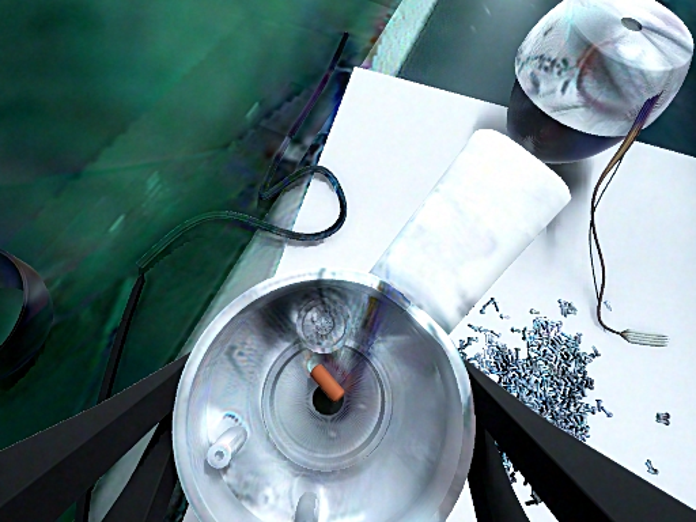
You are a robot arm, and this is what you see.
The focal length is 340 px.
**In this picture, how far from the camera is the spot at x=692, y=174?**
0.320 meters

**Say the depth of the white round plastic housing at x=253, y=439.**
0.106 meters

**Check whether the spot at x=485, y=207 lies at a greater depth than the spot at x=634, y=64.**
nope

**Which one's nearer, the rounded shell at x=567, y=64 or the spot at x=210, y=481?**
the spot at x=210, y=481

**Which is at a greater distance from the camera, the spot at x=373, y=176 or the black cord at x=109, y=385?**
the spot at x=373, y=176

